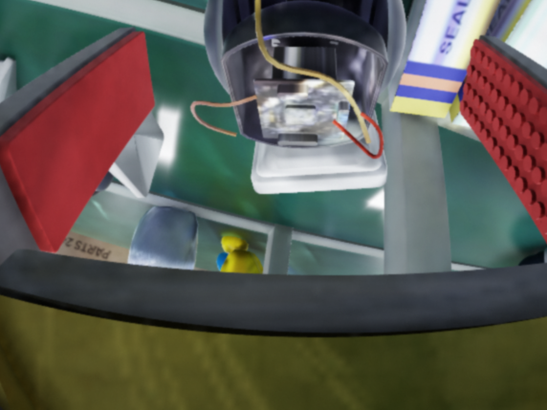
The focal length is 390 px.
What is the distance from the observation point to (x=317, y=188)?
288mm

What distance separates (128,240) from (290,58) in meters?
0.953

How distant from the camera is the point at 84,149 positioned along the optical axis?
6.6cm

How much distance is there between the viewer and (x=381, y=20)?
169 mm

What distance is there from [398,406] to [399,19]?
179 millimetres

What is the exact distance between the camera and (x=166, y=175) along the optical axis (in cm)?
64.2

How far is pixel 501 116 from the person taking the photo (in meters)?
0.072

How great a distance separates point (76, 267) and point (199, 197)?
26.93 inches

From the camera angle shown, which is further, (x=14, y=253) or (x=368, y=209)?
(x=368, y=209)

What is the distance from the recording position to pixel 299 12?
145 millimetres

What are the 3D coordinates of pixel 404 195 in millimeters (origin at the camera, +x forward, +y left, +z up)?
(322, -114, 7)

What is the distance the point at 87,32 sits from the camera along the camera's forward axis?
0.367m

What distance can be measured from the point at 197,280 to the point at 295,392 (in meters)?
0.011

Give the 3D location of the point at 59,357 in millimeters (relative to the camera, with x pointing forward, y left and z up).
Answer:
(21, 14, -10)

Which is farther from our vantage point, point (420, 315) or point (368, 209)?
point (368, 209)

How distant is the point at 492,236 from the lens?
708 millimetres

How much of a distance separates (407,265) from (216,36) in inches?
8.88

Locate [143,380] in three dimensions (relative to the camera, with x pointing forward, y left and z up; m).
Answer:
(0.021, 0.008, -0.011)

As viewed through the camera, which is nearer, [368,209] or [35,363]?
[35,363]

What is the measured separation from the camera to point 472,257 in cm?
82.6
